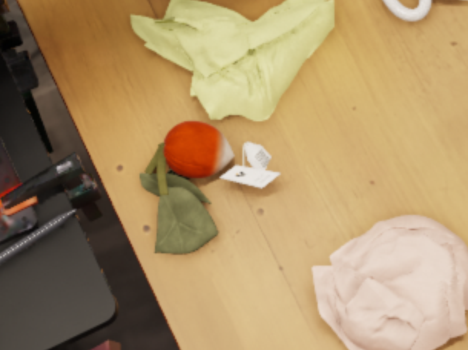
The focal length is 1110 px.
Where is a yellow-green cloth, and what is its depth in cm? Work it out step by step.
Pixel: (226, 86)
Opposite edges: (231, 114), (232, 10)
Size in pixels = √((232 - 231)² + (114 - 10)²) = 104 px
Actual size ≈ 12.9 cm
Distance = focal length · actual size / size in pixels = 1110 · 12.9 / 104 = 137.7 cm
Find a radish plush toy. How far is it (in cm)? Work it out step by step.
Pixel: (187, 226)
Opposite edges: (169, 253), (195, 121)
Size in pixels = √((195 - 169)² + (253 - 121)²) = 135 px
Actual size ≈ 15.1 cm
Distance = focal length · actual size / size in pixels = 1110 · 15.1 / 135 = 124.2 cm
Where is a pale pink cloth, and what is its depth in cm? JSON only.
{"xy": [410, 277], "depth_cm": 119.8}
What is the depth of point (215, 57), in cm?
127.2
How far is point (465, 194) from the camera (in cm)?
126.9
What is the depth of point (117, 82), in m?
1.314
